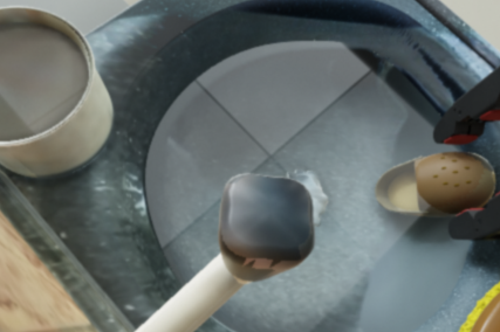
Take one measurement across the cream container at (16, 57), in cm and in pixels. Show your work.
Actual span ≈ 16.1 cm
Edge pixels: (35, 8), (35, 177)
Apparent span = 177 - 8 = 169 px
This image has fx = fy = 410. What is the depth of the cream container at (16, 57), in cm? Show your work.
Depth = focal length × actual span / apparent span = 410 × 16.1 / 169 = 39.1 cm
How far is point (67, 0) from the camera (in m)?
1.462
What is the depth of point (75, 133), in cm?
38.6
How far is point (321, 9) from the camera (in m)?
0.557
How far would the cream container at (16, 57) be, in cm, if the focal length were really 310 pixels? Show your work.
Depth = focal length × actual span / apparent span = 310 × 16.1 / 169 = 29.5 cm
